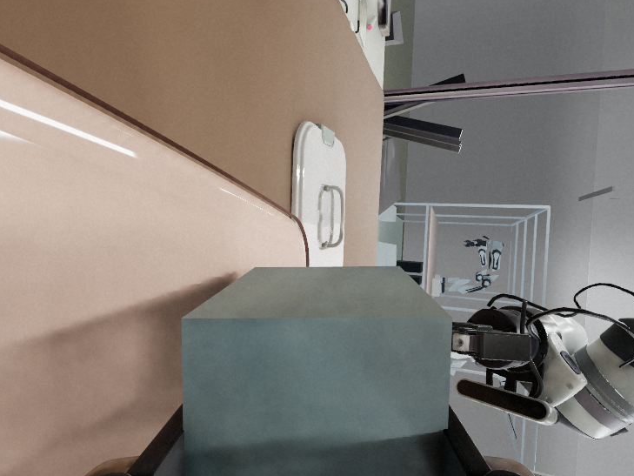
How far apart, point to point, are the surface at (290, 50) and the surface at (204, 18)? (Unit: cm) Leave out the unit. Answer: 19.8
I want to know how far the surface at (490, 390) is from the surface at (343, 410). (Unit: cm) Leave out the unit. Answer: 43.3
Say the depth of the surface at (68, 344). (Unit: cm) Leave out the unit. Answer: 11.0
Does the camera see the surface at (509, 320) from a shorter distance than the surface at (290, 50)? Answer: yes
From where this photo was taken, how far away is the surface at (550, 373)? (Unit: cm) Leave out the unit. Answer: 42.4
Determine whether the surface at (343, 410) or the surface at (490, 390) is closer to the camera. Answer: surface at (343, 410)
